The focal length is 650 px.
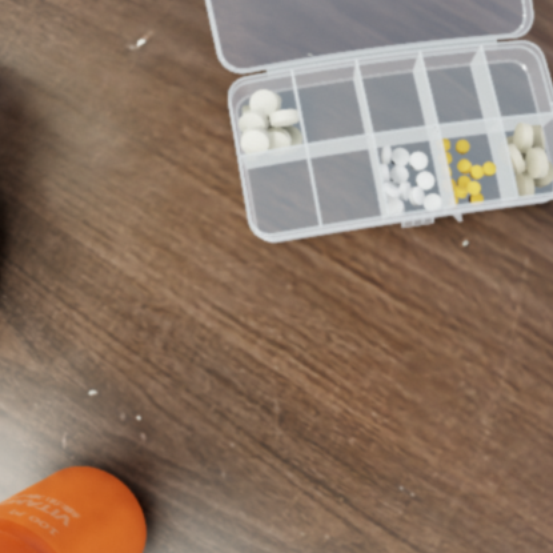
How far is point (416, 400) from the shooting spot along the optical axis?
250 mm

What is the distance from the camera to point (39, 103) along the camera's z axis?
0.884 feet

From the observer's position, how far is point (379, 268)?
0.254 meters

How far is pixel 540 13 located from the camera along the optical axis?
258 mm

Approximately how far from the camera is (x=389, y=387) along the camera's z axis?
251 mm

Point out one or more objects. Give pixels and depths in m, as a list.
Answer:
- orange bottle [79, 503]: 0.209 m

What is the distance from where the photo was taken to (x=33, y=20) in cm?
27.3

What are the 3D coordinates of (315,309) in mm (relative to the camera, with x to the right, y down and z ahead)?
(15, 13, 255)

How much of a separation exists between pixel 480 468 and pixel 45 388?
18.3 cm

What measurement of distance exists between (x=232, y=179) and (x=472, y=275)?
0.337 feet

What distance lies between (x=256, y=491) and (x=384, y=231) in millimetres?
115

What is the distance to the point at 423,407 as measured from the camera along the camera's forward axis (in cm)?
24.9

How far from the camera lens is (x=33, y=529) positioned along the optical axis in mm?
174

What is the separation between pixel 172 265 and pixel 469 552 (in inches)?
6.67

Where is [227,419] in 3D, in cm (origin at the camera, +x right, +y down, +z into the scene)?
(-1.9, 5.6, 25.4)
